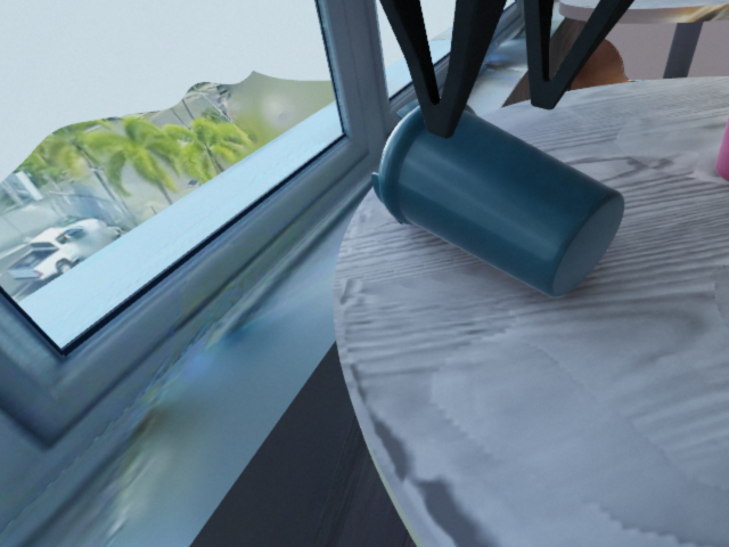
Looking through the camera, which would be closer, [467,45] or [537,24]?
[467,45]

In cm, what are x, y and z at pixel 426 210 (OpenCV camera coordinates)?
(3.8, -3.8, 24.1)

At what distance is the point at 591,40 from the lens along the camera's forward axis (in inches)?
8.08

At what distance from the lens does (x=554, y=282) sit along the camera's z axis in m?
0.20

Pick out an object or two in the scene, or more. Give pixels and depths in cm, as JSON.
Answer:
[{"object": "teal blue cup", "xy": [509, 193], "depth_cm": 20.1}]

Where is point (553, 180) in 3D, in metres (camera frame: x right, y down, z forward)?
(0.093, -0.046, 0.194)

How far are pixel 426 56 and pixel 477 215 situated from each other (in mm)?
80

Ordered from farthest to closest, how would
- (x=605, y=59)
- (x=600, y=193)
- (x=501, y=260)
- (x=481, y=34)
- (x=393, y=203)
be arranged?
(x=605, y=59), (x=393, y=203), (x=501, y=260), (x=600, y=193), (x=481, y=34)

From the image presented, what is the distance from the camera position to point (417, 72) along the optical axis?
18.4 centimetres

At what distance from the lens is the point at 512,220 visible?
199 millimetres

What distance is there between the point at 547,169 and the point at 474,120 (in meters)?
0.06

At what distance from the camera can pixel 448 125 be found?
7.27 inches

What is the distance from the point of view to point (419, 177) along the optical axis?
0.24m

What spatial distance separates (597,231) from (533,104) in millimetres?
96

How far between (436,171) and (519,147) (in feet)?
0.15

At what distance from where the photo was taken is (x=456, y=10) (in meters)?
0.15

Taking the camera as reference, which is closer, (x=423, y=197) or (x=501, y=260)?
(x=501, y=260)

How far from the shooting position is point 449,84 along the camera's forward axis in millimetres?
172
